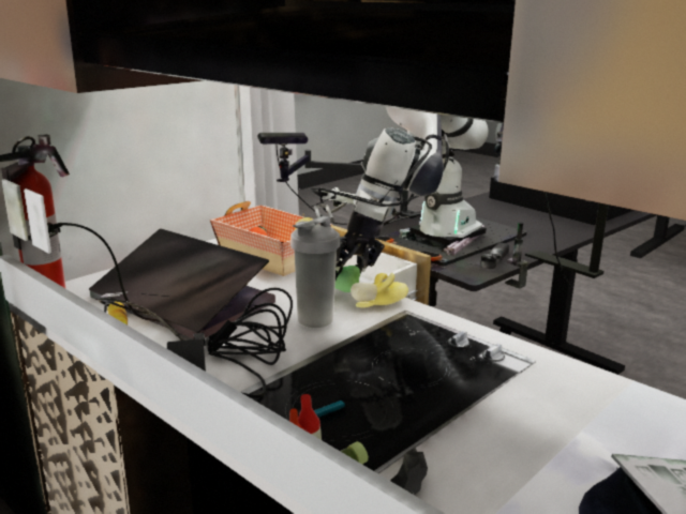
what is distance of the grey shaker bottle at (314, 291) to the camera
Answer in feet. Tell me briefly.
Roughly 4.5 ft.
From the camera, how far is the yellow plush toy at (366, 292)? Answer in feet. Tell me briefly.
About 4.9 ft.
What is the depth value of the spot at (645, 405)? Answer in feet. Tell me briefly.
Looks like 3.8 ft.
What is the distance between the grey shaker bottle at (314, 291) and the spot at (282, 420), measured point to point? Answer in feet. Tell me briefly.
I'd say 1.5 ft.
What's farther from the viewpoint: the spot at (287, 380) or the spot at (435, 166)? Tell me briefly.
The spot at (435, 166) is the farther one.
what is distance of the spot at (432, 51) to the camera
Answer in feet. Tell me briefly.
About 2.2 ft from the camera.
Compute the depth of the spot at (324, 287) in camera coordinates. Answer in feet. Tell me briefly.
It's roughly 4.5 ft from the lens.
